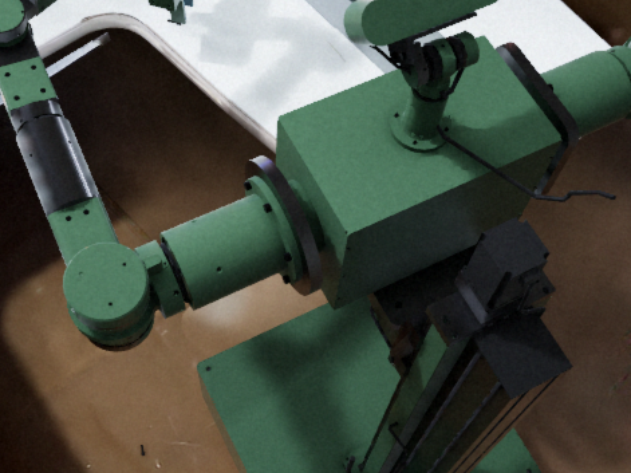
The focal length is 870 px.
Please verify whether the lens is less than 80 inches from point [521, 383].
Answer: yes
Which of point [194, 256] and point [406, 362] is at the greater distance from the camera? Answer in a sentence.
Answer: When point [194, 256] and point [406, 362] are compared by camera distance, the farther is point [406, 362].
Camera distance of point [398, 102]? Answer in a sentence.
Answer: Relative to the camera, point [398, 102] sits at a depth of 38.0 inches.
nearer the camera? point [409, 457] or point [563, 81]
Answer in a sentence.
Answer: Depth-wise, of point [409, 457] and point [563, 81], the nearer is point [563, 81].
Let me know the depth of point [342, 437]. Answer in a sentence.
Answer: The depth of point [342, 437] is 66.9 inches.
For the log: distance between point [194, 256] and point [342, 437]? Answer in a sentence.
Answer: The Euclidean distance from point [194, 256] to point [342, 437] measures 34.8 inches.
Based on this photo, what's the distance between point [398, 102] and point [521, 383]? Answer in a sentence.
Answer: Point [398, 102] and point [521, 383] sit about 13.1 inches from each other.
